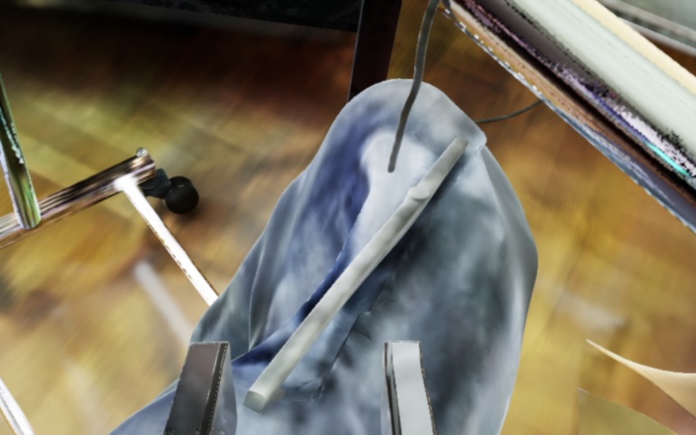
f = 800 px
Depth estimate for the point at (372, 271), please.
25.4 cm.
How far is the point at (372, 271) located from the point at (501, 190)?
11.8 cm.
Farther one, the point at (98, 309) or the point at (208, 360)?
The point at (98, 309).
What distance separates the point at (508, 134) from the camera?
138.0 cm.
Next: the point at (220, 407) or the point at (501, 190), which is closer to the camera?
The point at (220, 407).
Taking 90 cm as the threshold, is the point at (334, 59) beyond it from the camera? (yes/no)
Yes.
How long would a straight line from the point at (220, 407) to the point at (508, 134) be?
129.1 cm.
